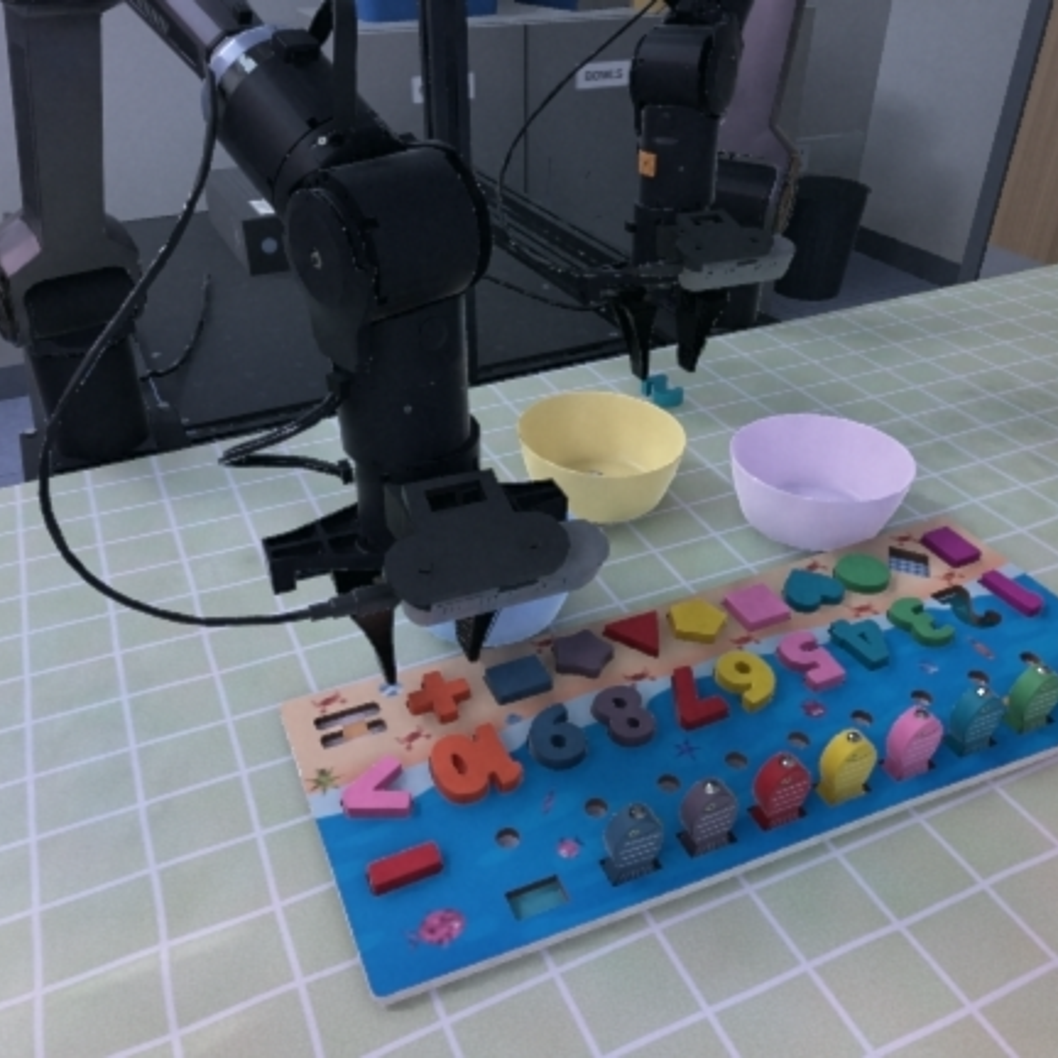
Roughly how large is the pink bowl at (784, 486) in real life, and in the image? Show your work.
Actual size ≈ 11.5 cm
Edge pixels: (735, 482), (912, 482)
Size in pixels = 912 − 735 = 177 px
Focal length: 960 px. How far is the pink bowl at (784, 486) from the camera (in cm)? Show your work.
Distance = focal length × actual size ÷ size in pixels = 960 × 11.5 ÷ 177 = 62.4 cm
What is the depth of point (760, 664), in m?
0.520
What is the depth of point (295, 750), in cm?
47.7
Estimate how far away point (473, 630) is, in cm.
48.5
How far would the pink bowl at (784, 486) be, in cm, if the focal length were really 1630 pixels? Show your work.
Distance = focal length × actual size ÷ size in pixels = 1630 × 11.5 ÷ 177 = 105.9 cm
